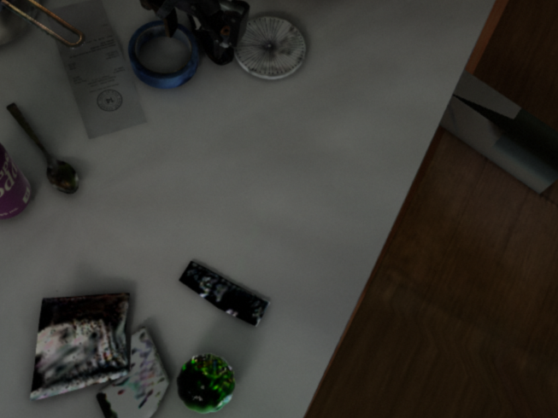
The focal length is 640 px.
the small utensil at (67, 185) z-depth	823 millimetres
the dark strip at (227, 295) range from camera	791 millimetres
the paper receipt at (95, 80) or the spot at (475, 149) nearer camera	the paper receipt at (95, 80)
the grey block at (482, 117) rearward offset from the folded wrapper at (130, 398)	879 millimetres
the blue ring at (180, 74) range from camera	873 millimetres
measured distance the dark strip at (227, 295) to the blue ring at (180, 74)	307 millimetres
